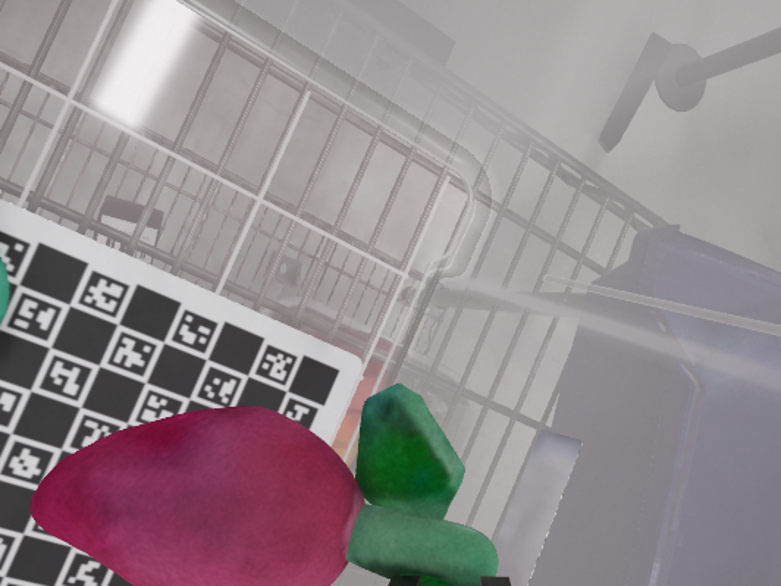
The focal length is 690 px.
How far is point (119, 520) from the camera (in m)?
0.15
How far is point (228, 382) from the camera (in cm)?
32.9
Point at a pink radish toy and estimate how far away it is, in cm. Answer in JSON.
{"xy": [254, 503], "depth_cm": 15.3}
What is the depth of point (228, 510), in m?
0.15
